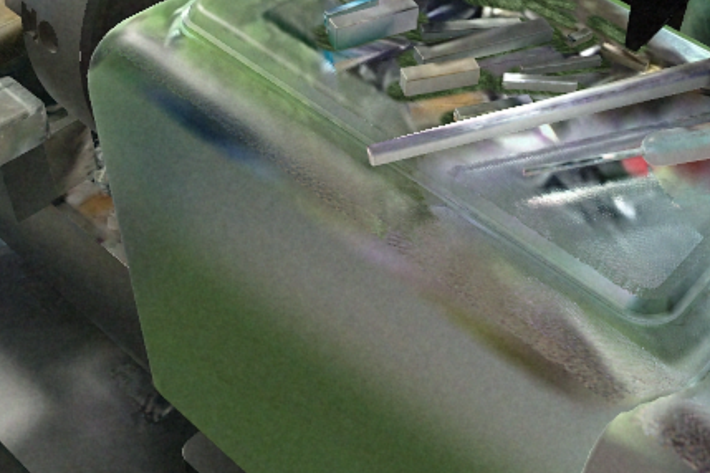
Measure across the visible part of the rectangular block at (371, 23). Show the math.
True size ≈ 7.5 cm
Opposite edges: (329, 35), (418, 11)
Apparent size = √((418 - 329)² + (35 - 11)²) = 92 px
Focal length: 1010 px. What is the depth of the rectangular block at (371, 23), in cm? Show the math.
Distance = focal length × true size / apparent size = 1010 × 7.5 / 92 = 82.3 cm
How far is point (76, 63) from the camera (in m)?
0.96
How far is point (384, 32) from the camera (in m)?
0.80
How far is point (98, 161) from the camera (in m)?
1.36
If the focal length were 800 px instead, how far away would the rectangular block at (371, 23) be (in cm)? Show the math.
Distance = focal length × true size / apparent size = 800 × 7.5 / 92 = 65.2 cm
